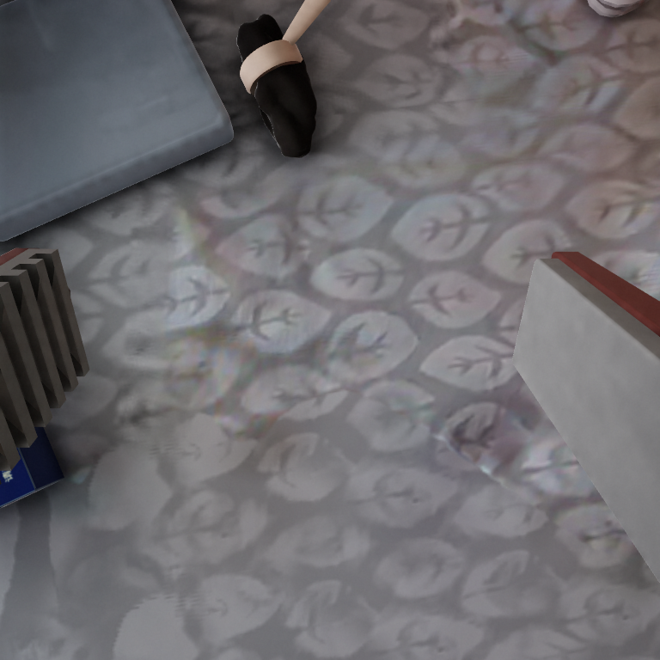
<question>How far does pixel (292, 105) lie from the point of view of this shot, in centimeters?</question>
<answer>13.9</answer>
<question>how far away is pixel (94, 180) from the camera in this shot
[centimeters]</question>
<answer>13.5</answer>
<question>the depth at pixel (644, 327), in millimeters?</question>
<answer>50</answer>
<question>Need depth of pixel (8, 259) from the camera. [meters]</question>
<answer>0.063</answer>
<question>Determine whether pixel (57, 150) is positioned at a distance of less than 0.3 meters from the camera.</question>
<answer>Yes</answer>
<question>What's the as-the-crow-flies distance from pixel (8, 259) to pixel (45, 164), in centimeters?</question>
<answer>8.7</answer>
